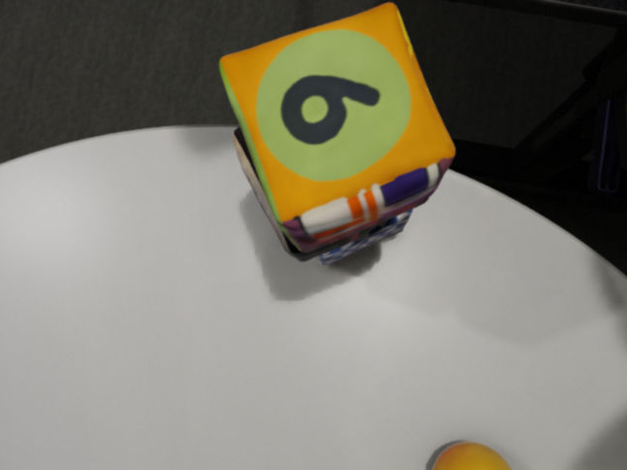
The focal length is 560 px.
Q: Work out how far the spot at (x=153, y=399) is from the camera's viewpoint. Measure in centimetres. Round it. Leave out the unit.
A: 45
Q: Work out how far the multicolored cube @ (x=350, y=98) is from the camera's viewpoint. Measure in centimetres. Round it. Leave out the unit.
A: 23
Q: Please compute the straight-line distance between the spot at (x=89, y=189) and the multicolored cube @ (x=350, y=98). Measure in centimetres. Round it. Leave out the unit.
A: 32
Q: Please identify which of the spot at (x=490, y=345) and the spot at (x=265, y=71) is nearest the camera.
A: spot at (x=265, y=71)
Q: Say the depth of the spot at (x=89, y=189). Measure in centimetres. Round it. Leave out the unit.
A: 47
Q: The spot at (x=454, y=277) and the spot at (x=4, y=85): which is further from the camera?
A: spot at (x=4, y=85)
